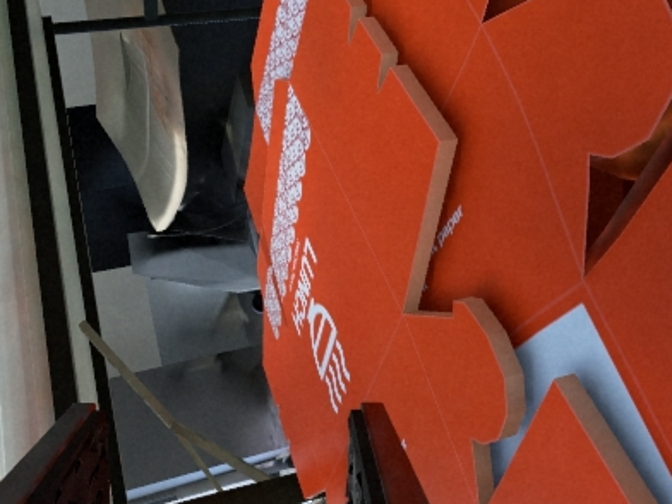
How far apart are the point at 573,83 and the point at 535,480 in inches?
4.05

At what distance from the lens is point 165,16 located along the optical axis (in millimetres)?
1329

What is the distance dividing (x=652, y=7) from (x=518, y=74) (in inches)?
1.67

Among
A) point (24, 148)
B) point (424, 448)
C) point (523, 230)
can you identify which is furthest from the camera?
point (24, 148)

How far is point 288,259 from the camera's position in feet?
1.218

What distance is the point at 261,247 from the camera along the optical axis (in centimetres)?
43.7

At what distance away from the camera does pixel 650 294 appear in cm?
13.3

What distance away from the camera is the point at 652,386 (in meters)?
0.138

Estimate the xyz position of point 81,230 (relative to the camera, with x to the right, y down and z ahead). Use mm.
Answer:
(-449, -38, 1057)

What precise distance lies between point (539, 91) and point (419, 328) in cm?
9.6

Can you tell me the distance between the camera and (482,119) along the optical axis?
0.177 m

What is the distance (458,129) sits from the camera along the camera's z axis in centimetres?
19.0

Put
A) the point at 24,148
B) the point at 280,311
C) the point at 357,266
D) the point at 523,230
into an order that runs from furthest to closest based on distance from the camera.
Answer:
1. the point at 24,148
2. the point at 280,311
3. the point at 357,266
4. the point at 523,230

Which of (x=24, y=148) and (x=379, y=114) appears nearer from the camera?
(x=379, y=114)

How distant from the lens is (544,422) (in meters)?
0.162

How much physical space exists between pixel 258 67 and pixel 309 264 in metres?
0.134

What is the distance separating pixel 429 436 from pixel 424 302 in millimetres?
48

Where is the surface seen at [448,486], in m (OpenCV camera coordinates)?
(0.039, 0.082, 0.221)

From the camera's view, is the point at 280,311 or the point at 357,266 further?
the point at 280,311

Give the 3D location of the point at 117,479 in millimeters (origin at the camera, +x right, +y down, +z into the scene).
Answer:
(-322, 334, 890)

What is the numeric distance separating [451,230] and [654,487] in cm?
9.2

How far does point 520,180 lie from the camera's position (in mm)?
167

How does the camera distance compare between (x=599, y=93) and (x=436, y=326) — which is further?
(x=436, y=326)
